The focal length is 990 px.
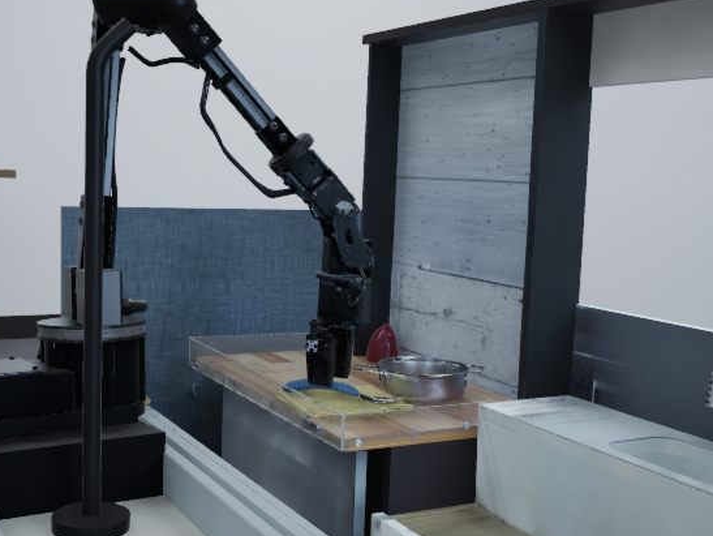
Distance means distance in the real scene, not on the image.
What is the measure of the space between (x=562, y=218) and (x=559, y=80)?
0.130 meters

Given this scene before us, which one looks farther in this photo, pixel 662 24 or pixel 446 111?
pixel 446 111

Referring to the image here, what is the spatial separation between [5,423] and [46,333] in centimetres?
8.9

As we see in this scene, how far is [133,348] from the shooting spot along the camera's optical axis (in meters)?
0.860

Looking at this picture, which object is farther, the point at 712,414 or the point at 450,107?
the point at 450,107

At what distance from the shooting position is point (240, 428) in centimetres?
112.3

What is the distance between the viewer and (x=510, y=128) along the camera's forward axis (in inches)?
41.17

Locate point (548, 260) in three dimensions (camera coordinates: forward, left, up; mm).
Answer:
(955, -183, 7)

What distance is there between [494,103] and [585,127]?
0.448 ft

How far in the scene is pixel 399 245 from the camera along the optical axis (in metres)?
1.243

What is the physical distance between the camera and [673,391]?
2.862 feet

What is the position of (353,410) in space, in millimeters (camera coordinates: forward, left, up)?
(942, 3, -136)

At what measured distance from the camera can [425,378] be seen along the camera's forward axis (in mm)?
1007

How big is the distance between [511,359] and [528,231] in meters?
0.164

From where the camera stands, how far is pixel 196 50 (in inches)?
34.88

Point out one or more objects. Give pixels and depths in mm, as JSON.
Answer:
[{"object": "spoon", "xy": [352, 391], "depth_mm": 974}, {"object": "silver metal pot", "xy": [412, 372], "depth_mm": 1096}]

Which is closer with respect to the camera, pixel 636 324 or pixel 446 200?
pixel 636 324

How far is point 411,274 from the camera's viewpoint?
1.220 metres
